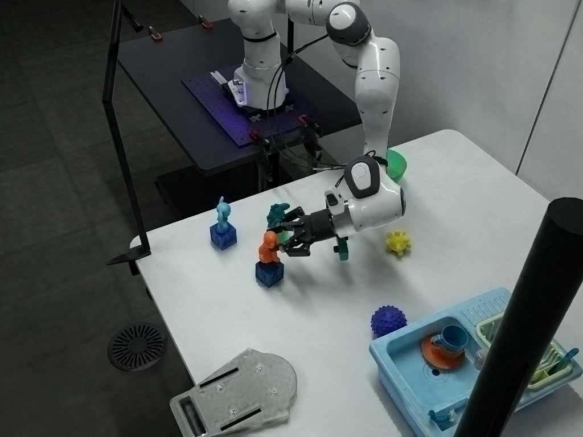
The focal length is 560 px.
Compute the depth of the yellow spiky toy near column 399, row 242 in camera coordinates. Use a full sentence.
The distance between the lens and the yellow spiky toy near column 399, row 242 is 1.54m.
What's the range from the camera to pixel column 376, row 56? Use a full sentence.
Seen from the camera, pixel column 376, row 56 lies at a depth of 1.40m.
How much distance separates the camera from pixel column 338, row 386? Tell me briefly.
The depth of pixel column 338, row 386 is 1.28m.
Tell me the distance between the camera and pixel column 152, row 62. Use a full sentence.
From the look of it, pixel column 152, row 62 is 2.11m from the camera.
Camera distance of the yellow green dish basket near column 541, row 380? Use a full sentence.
The scene depth at the yellow green dish basket near column 541, row 380 is 1.18m.
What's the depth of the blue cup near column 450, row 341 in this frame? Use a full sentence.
In camera coordinates, the blue cup near column 450, row 341 has a depth of 1.29m.
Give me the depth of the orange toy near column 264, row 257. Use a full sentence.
Seen from the camera, the orange toy near column 264, row 257 lies at a depth of 1.44m.
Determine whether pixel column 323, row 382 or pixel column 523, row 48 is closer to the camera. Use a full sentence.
For pixel column 323, row 382 versus pixel column 523, row 48, closer to the camera is pixel column 323, row 382.
